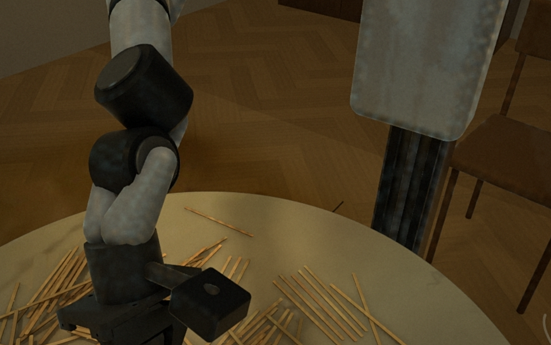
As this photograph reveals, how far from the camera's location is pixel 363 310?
64.8 cm

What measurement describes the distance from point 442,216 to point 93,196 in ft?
4.653

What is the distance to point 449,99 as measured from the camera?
0.647 meters

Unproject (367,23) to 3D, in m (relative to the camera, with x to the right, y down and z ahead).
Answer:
(0.122, -0.198, 0.658)

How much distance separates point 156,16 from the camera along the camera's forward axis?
1.569ft

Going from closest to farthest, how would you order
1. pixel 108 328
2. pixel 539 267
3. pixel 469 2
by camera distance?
1. pixel 108 328
2. pixel 469 2
3. pixel 539 267

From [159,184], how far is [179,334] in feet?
0.407

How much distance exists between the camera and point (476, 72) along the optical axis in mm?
621

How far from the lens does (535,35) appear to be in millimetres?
1522

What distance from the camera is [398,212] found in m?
0.921

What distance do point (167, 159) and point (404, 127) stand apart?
0.427 m

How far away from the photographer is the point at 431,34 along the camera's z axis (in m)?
0.620

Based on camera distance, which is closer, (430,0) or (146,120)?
(146,120)

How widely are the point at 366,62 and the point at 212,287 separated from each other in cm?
44.8

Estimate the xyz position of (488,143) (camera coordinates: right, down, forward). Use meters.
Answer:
(0.652, -0.088, 1.524)

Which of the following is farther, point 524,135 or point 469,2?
point 524,135

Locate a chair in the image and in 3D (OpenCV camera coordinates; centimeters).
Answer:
[536,174], at (73.2, 0.6, 139.5)

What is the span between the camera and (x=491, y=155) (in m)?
1.468
